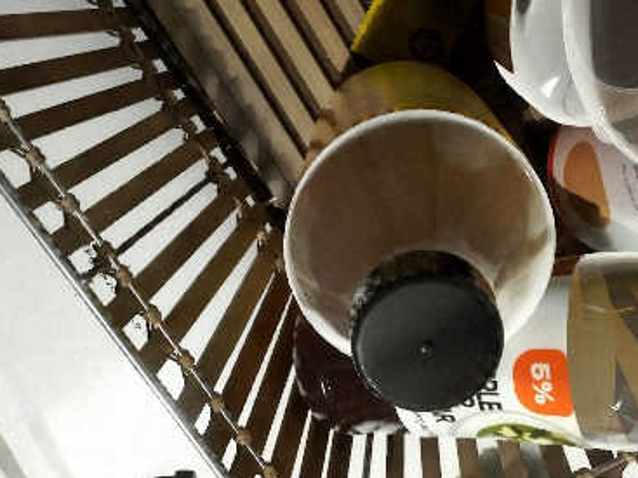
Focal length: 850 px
line length the slatted basket at <193, 26> to the surface at <120, 431>: 188 mm.
3D dist the surface at <181, 280> to the surface at <364, 82>: 141 mm.
depth of the slatted basket at <193, 26>: 333 mm.
farther item, the surface at <379, 369> vs the surface at <237, 54>: The surface at <237, 54>.
point-to-point distance the surface at <425, 70>–the surface at <237, 54>: 86 mm.
camera-nearest of the surface at <364, 82> and the surface at <120, 371>: The surface at <364, 82>.
the surface at <425, 70> vs the surface at <120, 431> farther: The surface at <120, 431>.
depth of the surface at <181, 280>: 375 mm.
